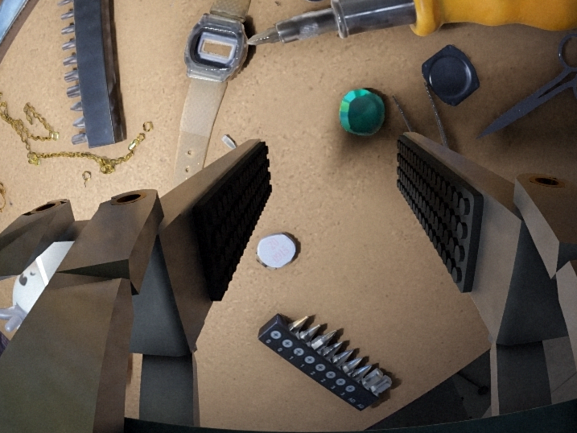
3D dist the labelled black bit strip @ (365, 389) to the plain black bit strip @ (94, 63) = 23.3 cm
3D distance between the watch @ (236, 2) and the spot at (162, 64) = 4.6 cm
nearer of the watch @ (236, 2) and the gold chain @ (137, 141) = The watch
